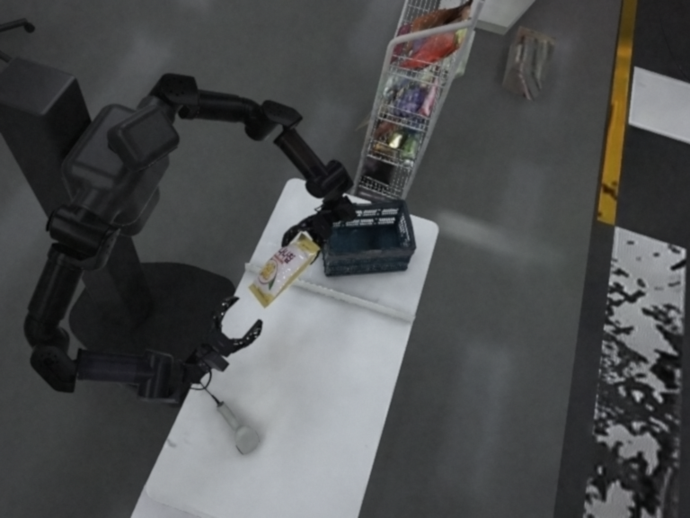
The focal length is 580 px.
<question>From where this photo was taken, how far away is the surface at <102, 316> (feet)?</question>
<answer>7.7 feet</answer>
<question>At what distance from the camera does the white wire rack at pixel <399, 39> appear (feet)?</question>
<answer>7.1 feet</answer>
<question>Work out how far the dark blue crate at pixel <351, 245> is from the camera's viewpoint. In feet, please.</question>
<answer>6.9 feet</answer>
<question>Need the closer of the yellow snack bag at pixel <280, 273> and the divider bar at pixel <407, 317> to the camera.</question>
<answer>The yellow snack bag</answer>
<question>is the surface at <94, 258> further away than 8 feet from cam</question>
<answer>No</answer>
